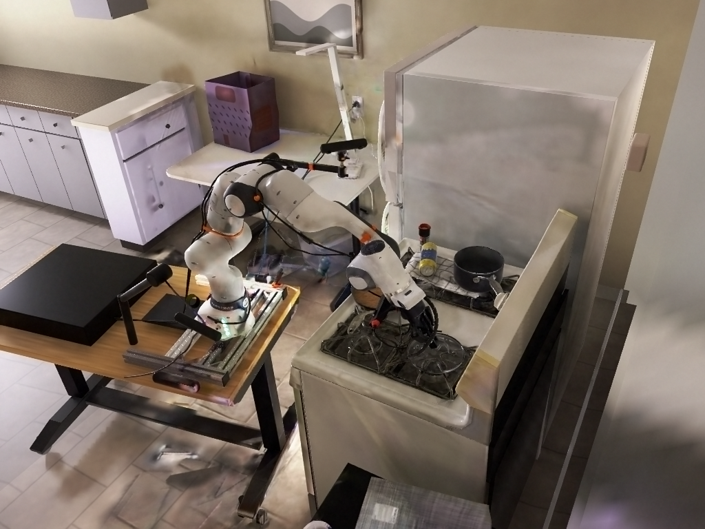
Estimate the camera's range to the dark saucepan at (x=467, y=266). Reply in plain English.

Its depth is about 2.04 m.

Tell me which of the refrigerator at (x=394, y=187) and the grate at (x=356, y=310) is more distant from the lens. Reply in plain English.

The refrigerator is further away.

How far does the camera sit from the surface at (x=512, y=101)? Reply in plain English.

Roughly 1.83 m from the viewpoint.

